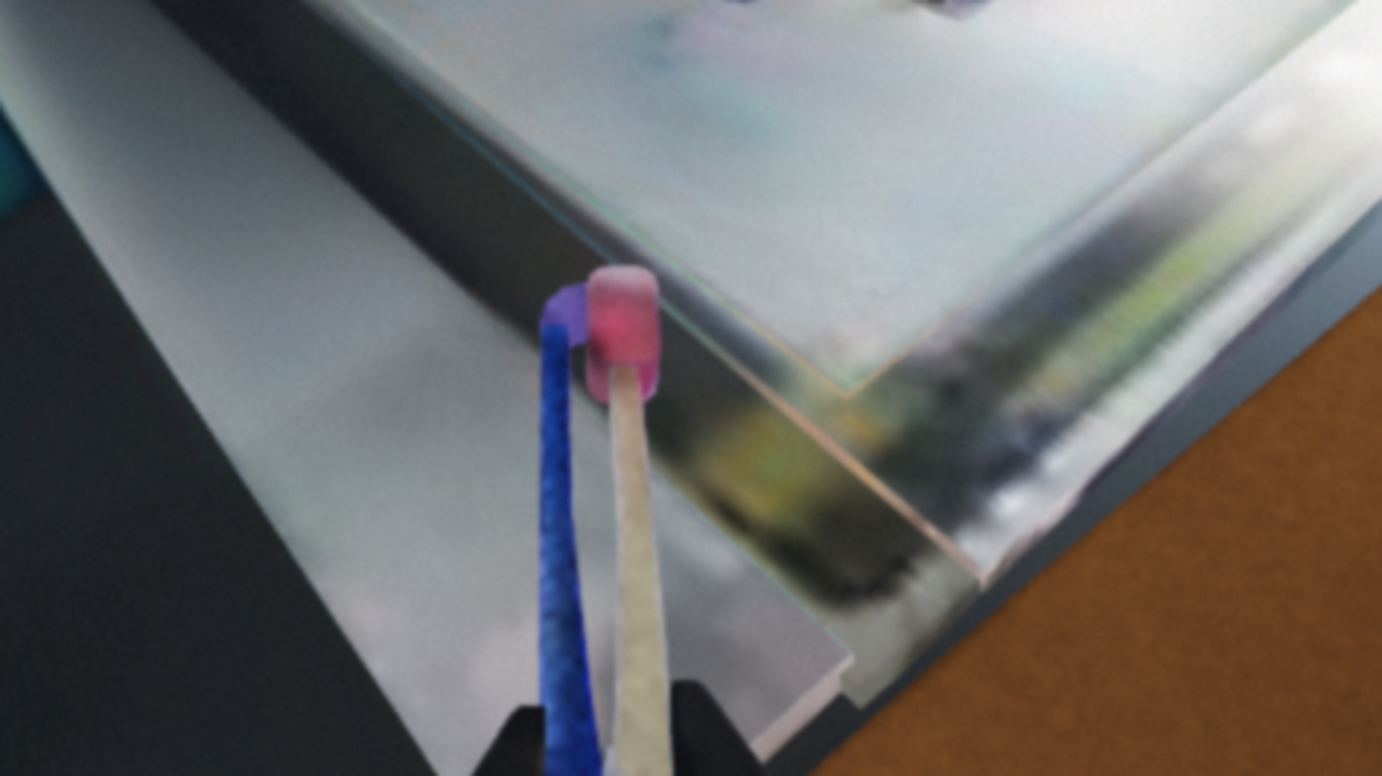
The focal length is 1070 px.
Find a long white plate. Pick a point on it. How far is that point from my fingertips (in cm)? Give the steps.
Where the fingertips would meet: at (608, 739), depth ≈ 11.1 cm
Long white plate: at (313, 278), depth ≈ 31.5 cm
Ahead = object depth − fingertip depth = 31.5 − 11.1 = 20.4 cm
Right of the fingertips ≈ -8.2 cm
Down from the fingertips ≈ -6.9 cm
Straight-line distance = √(ahead² + right² + down²) = √(20.4² + (-8.2)² + (-6.9)²) = 23.0 cm
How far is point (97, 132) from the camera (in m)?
0.389
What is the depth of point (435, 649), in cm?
23.8
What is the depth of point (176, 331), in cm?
31.9
